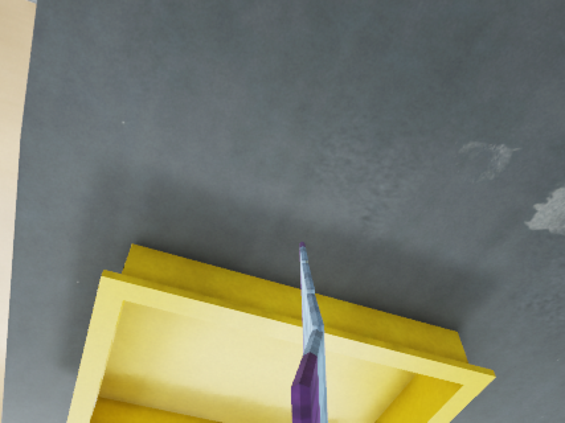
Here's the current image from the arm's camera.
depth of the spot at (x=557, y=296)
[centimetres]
53.0 cm.
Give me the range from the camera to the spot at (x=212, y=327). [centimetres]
The depth is 54.8 cm.
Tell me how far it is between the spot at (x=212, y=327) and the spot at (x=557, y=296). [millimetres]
Just about 356 mm.
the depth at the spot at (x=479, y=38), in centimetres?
Depth: 37.3 cm.
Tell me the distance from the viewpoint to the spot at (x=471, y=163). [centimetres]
Depth: 43.5 cm.
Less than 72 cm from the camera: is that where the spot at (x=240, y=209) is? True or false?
True.
